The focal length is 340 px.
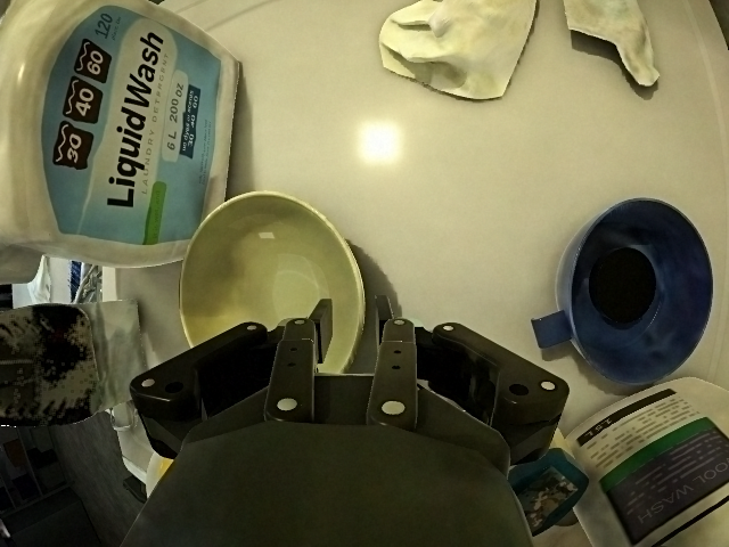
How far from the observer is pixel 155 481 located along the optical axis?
189 mm

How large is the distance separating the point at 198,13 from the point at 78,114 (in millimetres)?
278

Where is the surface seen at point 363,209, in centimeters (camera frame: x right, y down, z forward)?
(0.0, -4.5, 23.5)

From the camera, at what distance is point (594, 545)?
0.110 m

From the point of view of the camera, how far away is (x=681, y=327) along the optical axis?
0.480 feet

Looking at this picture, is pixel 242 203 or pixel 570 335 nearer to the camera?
pixel 570 335

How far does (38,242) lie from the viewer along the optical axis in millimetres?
122

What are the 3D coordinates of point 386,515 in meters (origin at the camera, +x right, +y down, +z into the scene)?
(0.002, 0.024, 0.028)

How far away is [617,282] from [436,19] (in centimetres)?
20.4

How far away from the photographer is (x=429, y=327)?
0.226 m

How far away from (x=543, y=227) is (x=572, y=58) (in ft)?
0.455

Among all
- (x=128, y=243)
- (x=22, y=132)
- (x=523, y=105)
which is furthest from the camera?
(x=523, y=105)

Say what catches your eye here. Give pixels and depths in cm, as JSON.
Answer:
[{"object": "crumpled white cloth", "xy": [452, 47], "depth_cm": 17.7}, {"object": "blue cup", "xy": [671, 345], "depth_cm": 14.8}, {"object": "black lid", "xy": [614, 299], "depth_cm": 17.4}, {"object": "off-white cloth", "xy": [605, 25], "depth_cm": 15.7}]

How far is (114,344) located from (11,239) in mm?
193

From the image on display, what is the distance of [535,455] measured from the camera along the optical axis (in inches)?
3.29

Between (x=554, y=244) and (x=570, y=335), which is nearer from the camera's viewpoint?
(x=570, y=335)

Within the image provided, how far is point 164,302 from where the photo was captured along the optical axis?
0.296 m

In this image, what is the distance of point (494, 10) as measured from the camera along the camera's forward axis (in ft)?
0.538
